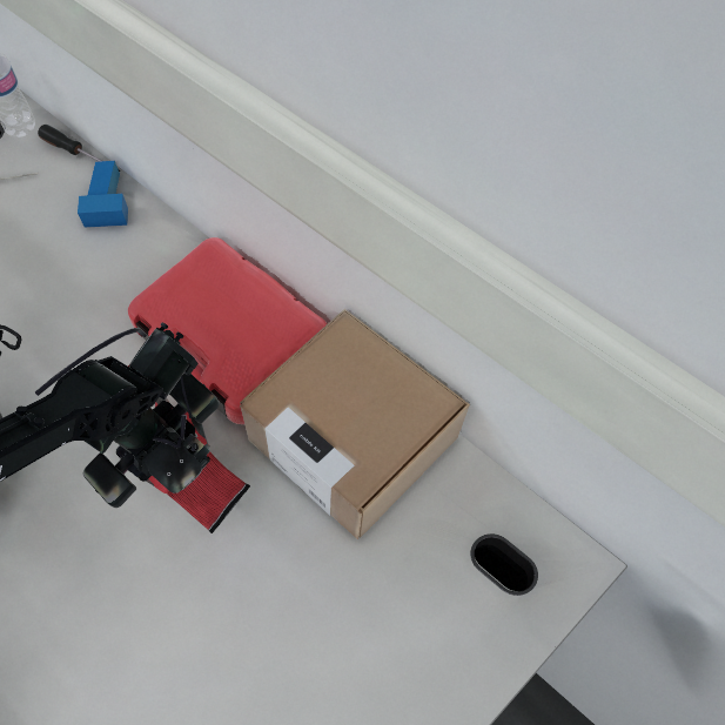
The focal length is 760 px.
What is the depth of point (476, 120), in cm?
70.1
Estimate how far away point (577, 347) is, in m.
0.75
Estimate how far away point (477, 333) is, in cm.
86.7
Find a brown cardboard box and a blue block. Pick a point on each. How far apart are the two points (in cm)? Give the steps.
Brown cardboard box: at (361, 424), depth ~ 106.7 cm
Blue block: at (103, 210), depth ~ 136.1 cm
Offset across the image ~ 56.7 cm
Depth offset = 136.1 - 106.7 = 29.4 cm
Total distance = sqrt(offset across the image**2 + depth offset**2) = sqrt(56.7**2 + 29.4**2) = 63.9 cm
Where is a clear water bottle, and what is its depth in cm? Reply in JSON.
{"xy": [6, 102], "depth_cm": 143.5}
